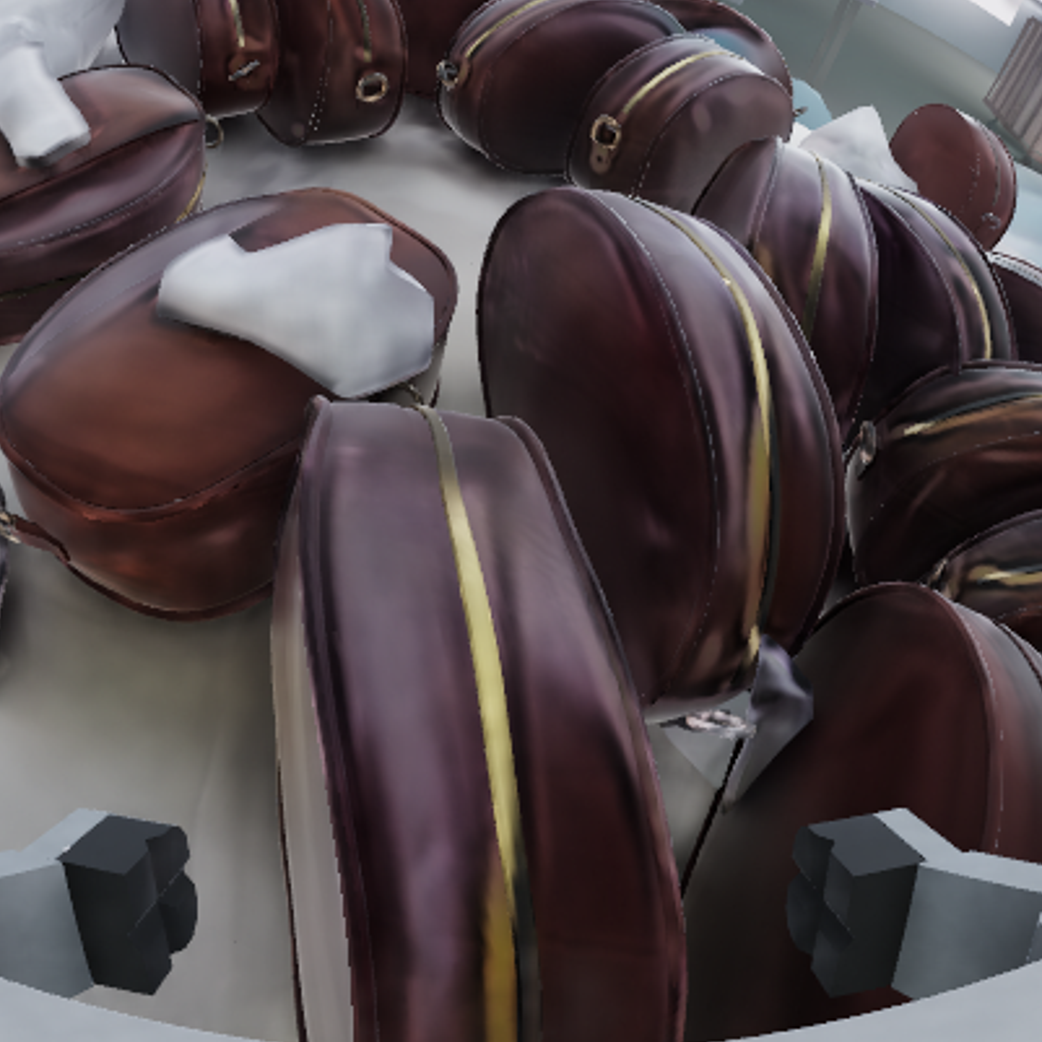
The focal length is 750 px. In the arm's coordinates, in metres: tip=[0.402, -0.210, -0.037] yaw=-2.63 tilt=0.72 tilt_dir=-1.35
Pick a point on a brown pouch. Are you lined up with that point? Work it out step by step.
Brown pouch: pixel (123, 159)
Going straight down, the gripper lands at: (430, 920)
Error right in the picture ≈ -0.192 m
Error up in the picture ≈ 0.356 m
Picture right, in the arm's axes = (cos(yaw), sin(yaw)) = (cos(-2.63), sin(-2.63)) = (-0.872, -0.490)
Picture up, in the arm's axes = (-sin(yaw), cos(yaw)) = (0.490, -0.872)
Move = error right · picture right + error up · picture up = -0.192 · (-0.872, -0.490) + 0.356 · (0.490, -0.872) = (0.342, -0.216) m
Target = tip + move = (0.402, -0.210) + (0.342, -0.216) = (0.744, -0.426) m
Distance to move = √(0.342² + (-0.216)²) = 0.404 m
Lined up (within 0.02 m)? 0.404 ≥ 0.02, so no
